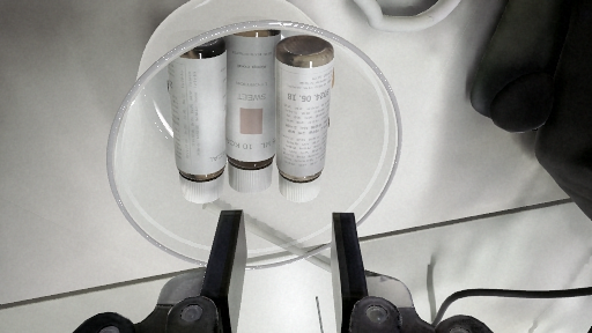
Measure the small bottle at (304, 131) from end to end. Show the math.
Actual size ≈ 7.9 cm
Edge pixels: (304, 34), (304, 202)
Size in pixels = 202 − 34 = 168 px
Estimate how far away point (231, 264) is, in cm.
12.3
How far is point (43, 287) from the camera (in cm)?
28.3
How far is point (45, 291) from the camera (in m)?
0.28
